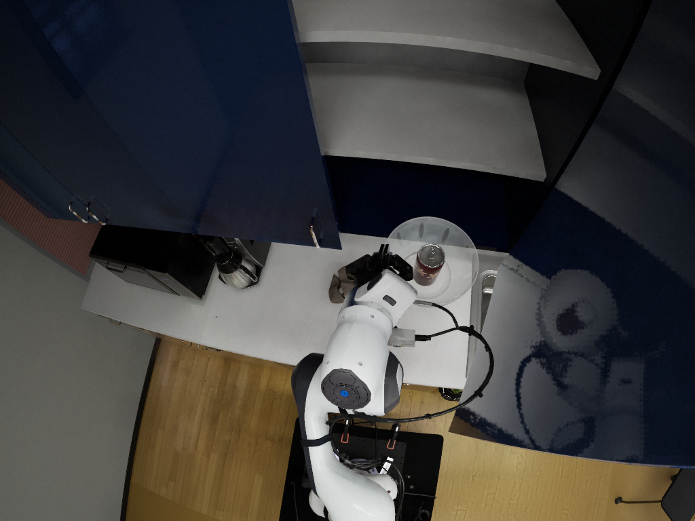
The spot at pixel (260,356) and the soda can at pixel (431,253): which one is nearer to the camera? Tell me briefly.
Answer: the soda can at pixel (431,253)
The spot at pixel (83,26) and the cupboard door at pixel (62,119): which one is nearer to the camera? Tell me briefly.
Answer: the spot at pixel (83,26)
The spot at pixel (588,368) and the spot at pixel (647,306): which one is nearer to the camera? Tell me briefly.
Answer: the spot at pixel (647,306)
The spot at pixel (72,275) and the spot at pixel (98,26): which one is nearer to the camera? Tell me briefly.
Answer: the spot at pixel (98,26)
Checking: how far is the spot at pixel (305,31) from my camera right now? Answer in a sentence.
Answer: It's 404 mm away.
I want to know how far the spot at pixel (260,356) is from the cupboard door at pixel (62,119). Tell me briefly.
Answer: Around 1128 mm, point to point.
